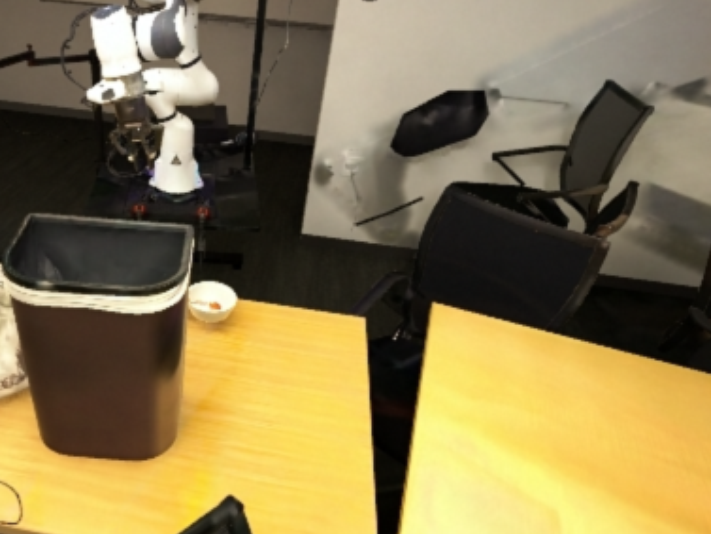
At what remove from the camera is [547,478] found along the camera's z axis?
1.24m

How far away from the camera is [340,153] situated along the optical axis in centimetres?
307.0

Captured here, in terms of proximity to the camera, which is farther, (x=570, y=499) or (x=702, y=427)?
(x=702, y=427)

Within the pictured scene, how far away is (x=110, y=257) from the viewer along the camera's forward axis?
1.00 m

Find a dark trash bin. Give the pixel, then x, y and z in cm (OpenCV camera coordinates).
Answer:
(136, 376), at (-36.7, 18.4, 90.8)

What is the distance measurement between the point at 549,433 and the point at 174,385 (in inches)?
32.14

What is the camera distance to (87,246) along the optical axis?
98.2 centimetres

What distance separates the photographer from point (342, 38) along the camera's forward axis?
278.4 cm

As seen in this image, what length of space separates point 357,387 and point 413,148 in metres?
1.86

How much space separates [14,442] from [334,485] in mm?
624

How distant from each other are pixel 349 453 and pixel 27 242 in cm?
73.9

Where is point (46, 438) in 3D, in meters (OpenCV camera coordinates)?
(-0.583, 0.326, 0.981)

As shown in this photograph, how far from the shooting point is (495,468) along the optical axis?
1.23m

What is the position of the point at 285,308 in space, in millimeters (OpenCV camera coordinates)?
(-195, 112, 1540)

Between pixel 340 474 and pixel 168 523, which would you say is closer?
pixel 168 523

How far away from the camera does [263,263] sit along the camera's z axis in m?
3.09

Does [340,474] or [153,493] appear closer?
[153,493]

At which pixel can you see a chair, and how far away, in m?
(610, 155), 2.622 m

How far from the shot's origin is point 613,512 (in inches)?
47.52
